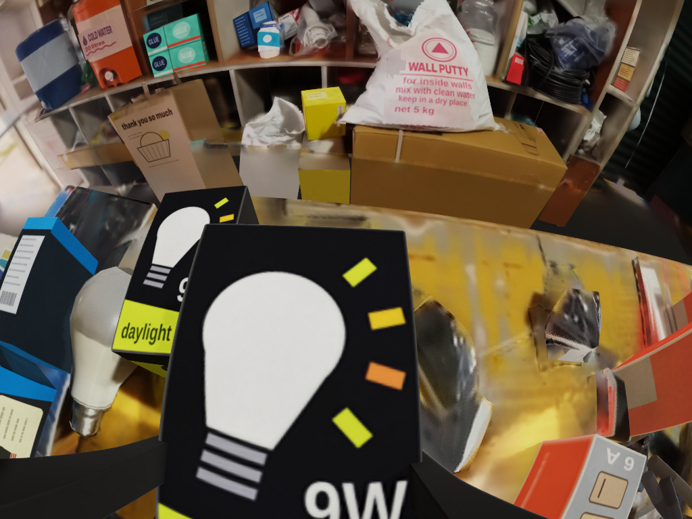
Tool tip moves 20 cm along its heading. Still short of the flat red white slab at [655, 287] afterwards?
no

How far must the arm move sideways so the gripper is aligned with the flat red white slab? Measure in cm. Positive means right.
32

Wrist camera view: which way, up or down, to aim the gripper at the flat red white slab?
up

